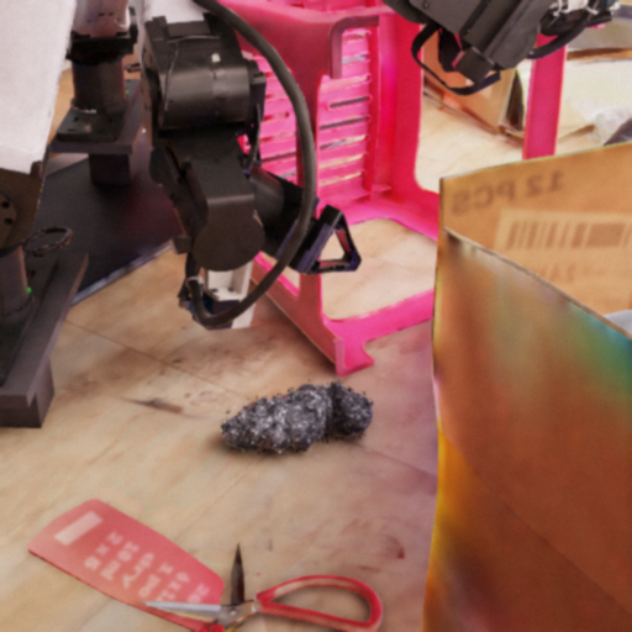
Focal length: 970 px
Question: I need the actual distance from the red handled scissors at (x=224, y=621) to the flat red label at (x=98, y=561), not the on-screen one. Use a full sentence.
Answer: distance from the red handled scissors at (x=224, y=621) to the flat red label at (x=98, y=561) is roughly 111mm

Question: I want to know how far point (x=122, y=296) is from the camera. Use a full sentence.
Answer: Point (x=122, y=296) lies at roughly 1032mm from the camera.

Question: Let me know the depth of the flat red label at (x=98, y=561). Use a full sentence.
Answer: From where the picture was taken, the flat red label at (x=98, y=561) is about 711mm away.

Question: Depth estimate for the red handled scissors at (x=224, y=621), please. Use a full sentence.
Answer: The red handled scissors at (x=224, y=621) has a depth from the camera of 664mm.

